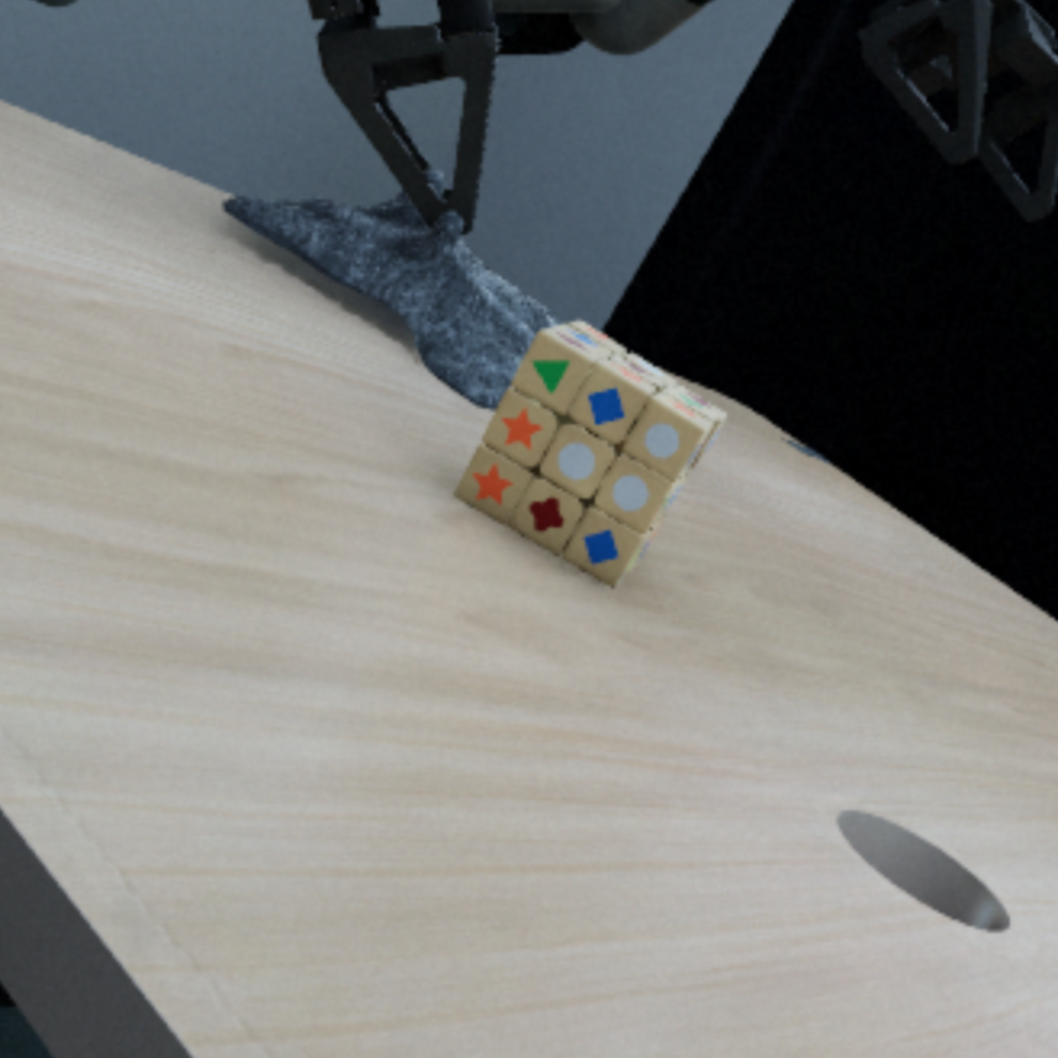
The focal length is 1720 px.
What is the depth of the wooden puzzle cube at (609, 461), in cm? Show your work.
True size ≈ 6.1 cm
Edges: (501, 399), (675, 499)
Apparent size = √((675 − 501)² + (499 − 399)²) = 201 px
Distance from the camera = focal length × true size ÷ apparent size = 1720 × 6.1 ÷ 201 = 52.2 cm
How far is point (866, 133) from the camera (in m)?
2.32
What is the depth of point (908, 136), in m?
2.30
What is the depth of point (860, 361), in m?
2.26
